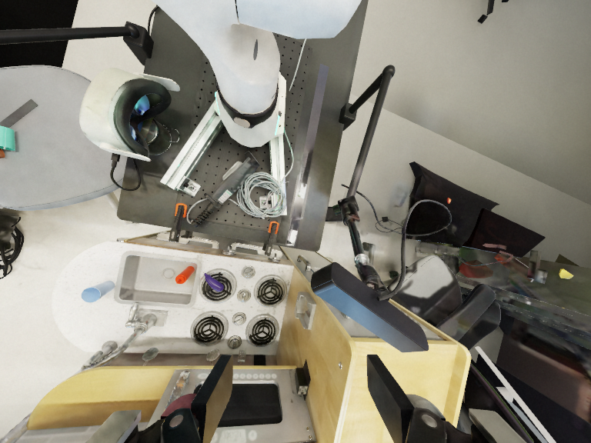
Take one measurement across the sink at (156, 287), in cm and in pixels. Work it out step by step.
Actual span ~ 18.7 cm
Edge pixels: (154, 306), (161, 254)
Apparent span = sqrt((161 - 154)**2 + (306 - 254)**2) = 52 px
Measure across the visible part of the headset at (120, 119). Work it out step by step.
Actual span ~ 18.0 cm
Edge pixels: (107, 151), (140, 73)
Apparent span = sqrt((140 - 107)**2 + (151 - 73)**2) = 85 px
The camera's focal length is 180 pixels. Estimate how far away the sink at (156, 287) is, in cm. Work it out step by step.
Distance from the camera = focal length * actual span / apparent span = 180 * 18.7 / 52 = 64.7 cm
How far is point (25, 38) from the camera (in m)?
0.31
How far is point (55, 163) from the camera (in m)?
0.63
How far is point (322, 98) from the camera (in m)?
0.59
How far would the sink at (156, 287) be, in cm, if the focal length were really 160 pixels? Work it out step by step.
Distance from the camera = focal length * actual span / apparent span = 160 * 18.7 / 52 = 57.5 cm
